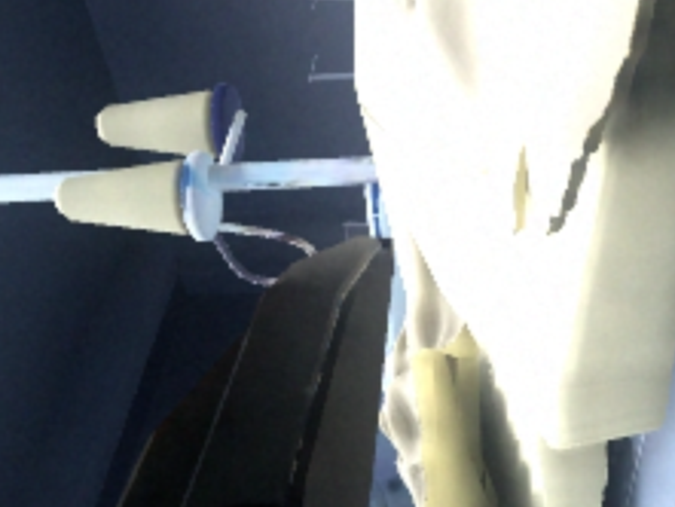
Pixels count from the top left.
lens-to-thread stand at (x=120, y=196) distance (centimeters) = 73
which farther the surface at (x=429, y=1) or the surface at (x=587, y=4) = surface at (x=429, y=1)
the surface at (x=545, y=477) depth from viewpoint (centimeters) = 23
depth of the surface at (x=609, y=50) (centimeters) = 10
